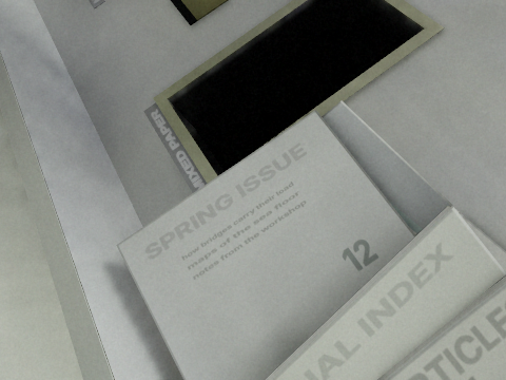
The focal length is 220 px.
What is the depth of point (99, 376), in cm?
14.7
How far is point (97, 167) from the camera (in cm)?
27.8
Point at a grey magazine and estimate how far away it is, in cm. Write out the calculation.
Pixel: (380, 316)
Edges: (357, 290), (408, 353)
Span in the image = sqrt((408 - 357)**2 + (353 - 290)**2) = 81 px
True span ~ 4.7 cm
Distance = focal length * true span / span in the image = 220 * 4.7 / 81 = 12.8 cm
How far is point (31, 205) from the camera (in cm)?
19.2
